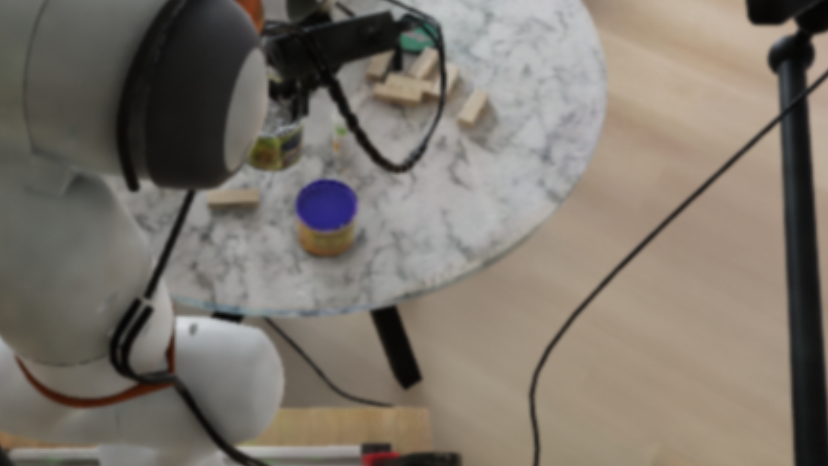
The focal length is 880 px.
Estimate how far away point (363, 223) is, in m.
1.277
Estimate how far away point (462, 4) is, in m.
1.539
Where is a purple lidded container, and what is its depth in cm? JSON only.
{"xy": [338, 206], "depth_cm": 120.8}
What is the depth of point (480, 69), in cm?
145.2
